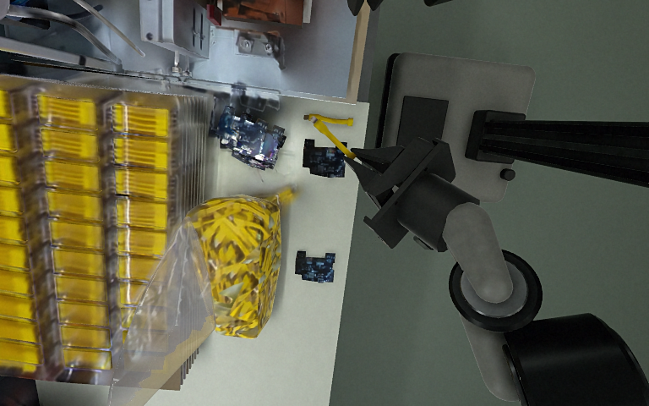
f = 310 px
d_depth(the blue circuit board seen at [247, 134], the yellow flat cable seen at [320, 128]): 6.5 centimetres
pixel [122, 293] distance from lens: 39.3 centimetres
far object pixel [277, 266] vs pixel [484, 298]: Pixel [277, 266]
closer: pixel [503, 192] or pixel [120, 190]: Pixel [120, 190]
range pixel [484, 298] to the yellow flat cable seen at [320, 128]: 22.5 centimetres
